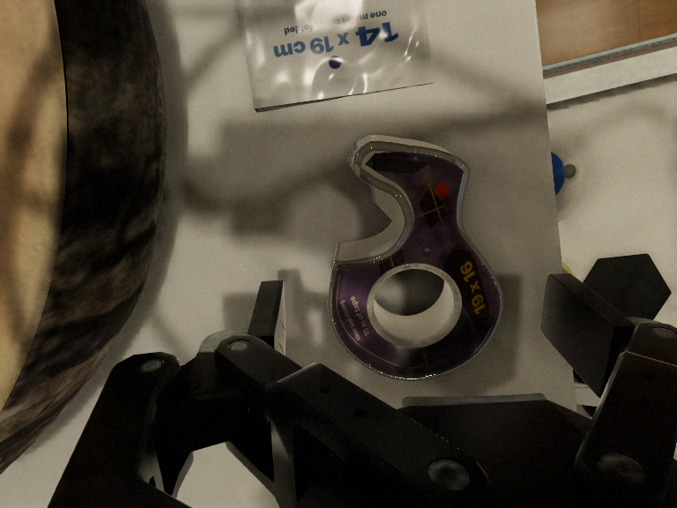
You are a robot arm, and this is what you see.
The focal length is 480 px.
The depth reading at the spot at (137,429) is 3.3 in.
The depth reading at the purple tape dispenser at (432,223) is 5.7 in.
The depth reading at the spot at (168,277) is 7.1 in.
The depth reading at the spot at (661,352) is 4.2 in.
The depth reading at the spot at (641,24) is 32.1 in.
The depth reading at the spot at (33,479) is 8.3 in.
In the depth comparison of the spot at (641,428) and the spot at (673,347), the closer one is the spot at (641,428).
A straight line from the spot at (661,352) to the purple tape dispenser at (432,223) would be 2.6 in long.
